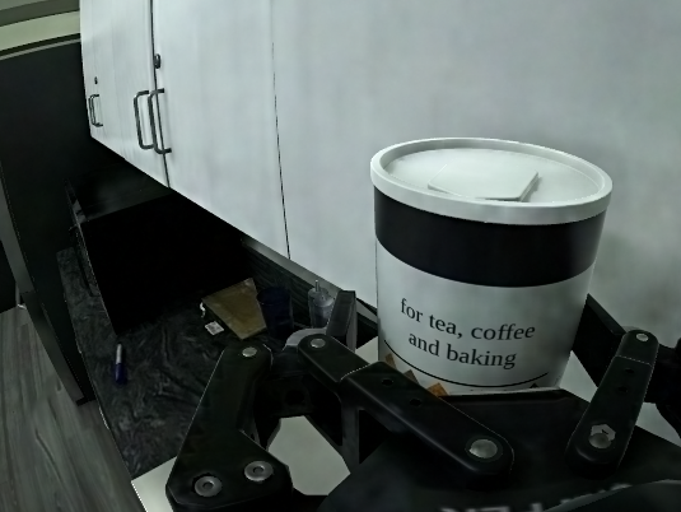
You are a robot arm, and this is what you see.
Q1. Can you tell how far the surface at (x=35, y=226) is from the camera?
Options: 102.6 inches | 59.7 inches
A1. 59.7 inches

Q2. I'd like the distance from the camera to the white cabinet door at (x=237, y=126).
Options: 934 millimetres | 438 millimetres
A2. 438 millimetres

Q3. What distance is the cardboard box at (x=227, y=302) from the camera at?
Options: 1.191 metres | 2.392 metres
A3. 1.191 metres

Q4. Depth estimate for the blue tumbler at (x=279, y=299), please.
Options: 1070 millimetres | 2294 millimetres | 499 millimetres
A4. 1070 millimetres

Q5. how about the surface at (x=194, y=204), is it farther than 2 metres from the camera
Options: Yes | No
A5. No

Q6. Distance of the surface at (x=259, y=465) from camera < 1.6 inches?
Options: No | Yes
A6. No

